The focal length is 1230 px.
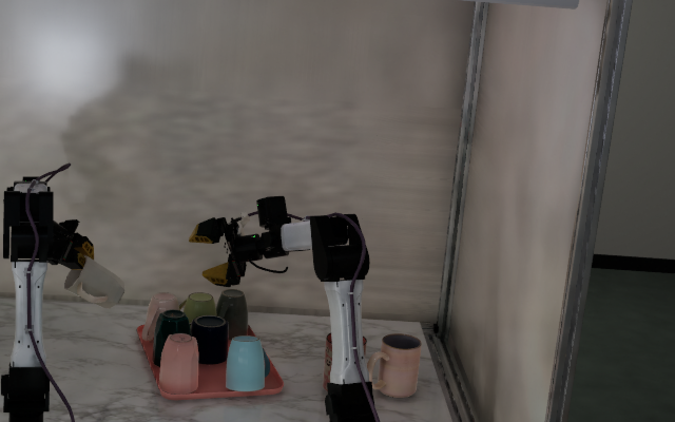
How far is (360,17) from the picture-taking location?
2901 mm

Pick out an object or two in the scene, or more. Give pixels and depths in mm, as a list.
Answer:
- light blue mug (246,363): 2579 mm
- white mug (95,284): 2625 mm
- pink mug (173,367): 2561 mm
- pale peach mug (406,346): 2704 mm

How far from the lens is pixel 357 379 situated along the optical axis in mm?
2321

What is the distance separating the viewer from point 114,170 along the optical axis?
297.0cm

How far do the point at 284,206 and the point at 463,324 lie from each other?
62.2cm

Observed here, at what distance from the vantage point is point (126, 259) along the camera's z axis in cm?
303.8

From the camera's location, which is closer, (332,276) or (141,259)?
(332,276)

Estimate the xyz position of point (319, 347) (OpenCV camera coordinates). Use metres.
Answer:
(-0.043, 0.320, 2.886)

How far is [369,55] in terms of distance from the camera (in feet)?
9.610

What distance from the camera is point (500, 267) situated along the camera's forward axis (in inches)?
103.19

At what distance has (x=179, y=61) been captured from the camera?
2.903 m

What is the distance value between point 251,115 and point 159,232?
1.216 ft

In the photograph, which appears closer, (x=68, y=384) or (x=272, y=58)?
(x=68, y=384)

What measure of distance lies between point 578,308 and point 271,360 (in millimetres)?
986

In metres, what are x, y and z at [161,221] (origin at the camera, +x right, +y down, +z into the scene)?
(-0.430, 0.025, 3.016)

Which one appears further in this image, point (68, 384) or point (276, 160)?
point (276, 160)

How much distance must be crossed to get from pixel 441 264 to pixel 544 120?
2.757ft

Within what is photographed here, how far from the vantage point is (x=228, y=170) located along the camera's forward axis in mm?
2989
